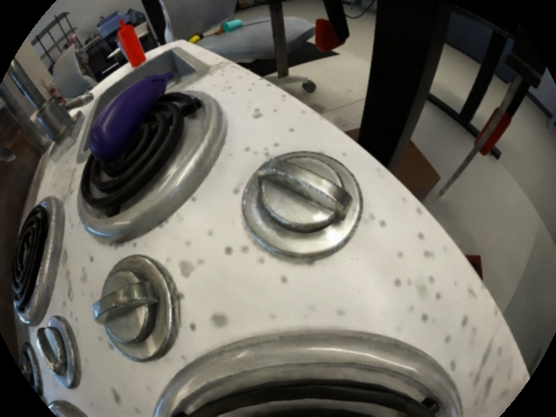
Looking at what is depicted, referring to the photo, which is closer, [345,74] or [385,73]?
[385,73]

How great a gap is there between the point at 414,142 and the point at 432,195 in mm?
290

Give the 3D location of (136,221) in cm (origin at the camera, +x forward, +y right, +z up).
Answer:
(8.9, -7.1, -0.6)

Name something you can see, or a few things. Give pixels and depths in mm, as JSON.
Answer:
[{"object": "purple eggplant", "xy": [134, 105], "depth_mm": 96}, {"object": "chair", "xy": [82, 83], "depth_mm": 951}, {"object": "red sauce bottle", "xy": [137, 51], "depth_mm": 260}, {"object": "hob knob", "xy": [120, 307], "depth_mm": 61}, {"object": "stove knob", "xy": [313, 203], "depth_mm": 78}]

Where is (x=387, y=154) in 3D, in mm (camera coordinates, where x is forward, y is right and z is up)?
(298, 177, 87)

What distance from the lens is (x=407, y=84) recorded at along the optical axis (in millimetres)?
190

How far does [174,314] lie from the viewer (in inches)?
2.80

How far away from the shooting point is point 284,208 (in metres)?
0.08

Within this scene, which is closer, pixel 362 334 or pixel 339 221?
pixel 362 334

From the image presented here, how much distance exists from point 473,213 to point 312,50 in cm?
160.6

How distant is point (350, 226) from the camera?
0.08 metres

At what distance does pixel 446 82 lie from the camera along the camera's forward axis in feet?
3.48

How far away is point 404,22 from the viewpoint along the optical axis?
133mm

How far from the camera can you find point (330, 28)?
22.4 centimetres

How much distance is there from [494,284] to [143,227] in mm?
1013

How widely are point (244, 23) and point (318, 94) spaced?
55.4 centimetres

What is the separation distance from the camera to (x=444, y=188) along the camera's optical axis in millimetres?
137

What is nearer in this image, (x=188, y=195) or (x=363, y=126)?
(x=188, y=195)
